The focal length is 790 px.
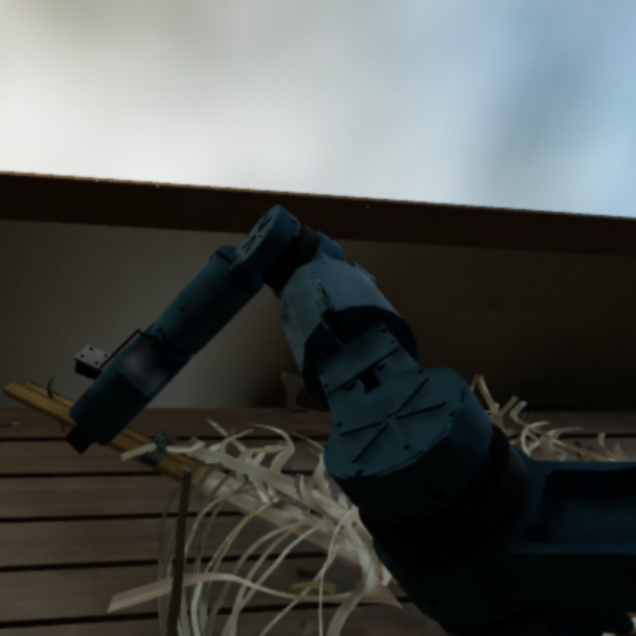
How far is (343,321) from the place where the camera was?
0.45 m

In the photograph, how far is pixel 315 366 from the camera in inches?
17.63

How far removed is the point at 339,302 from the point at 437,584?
0.554ft

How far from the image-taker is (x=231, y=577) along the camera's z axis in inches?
23.64

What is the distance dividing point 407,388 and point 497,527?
0.07 meters

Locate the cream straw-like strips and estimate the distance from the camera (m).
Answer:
[272, 506], 0.746 m

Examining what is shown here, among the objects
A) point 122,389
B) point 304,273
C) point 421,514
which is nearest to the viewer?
point 421,514

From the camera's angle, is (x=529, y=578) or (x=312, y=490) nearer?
(x=529, y=578)

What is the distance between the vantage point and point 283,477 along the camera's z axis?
2.478 ft

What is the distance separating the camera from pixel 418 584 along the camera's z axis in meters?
0.35

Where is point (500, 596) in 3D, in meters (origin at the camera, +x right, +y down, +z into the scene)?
(0.080, 0.122, 0.348)

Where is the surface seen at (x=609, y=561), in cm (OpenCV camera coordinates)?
(11.1, 9.3, 30.8)

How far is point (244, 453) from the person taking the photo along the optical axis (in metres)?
0.78

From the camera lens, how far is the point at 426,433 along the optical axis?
13.21 inches

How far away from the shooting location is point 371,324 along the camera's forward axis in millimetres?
449

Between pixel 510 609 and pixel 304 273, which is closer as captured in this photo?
pixel 510 609

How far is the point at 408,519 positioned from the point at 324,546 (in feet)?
1.31

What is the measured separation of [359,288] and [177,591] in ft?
0.94
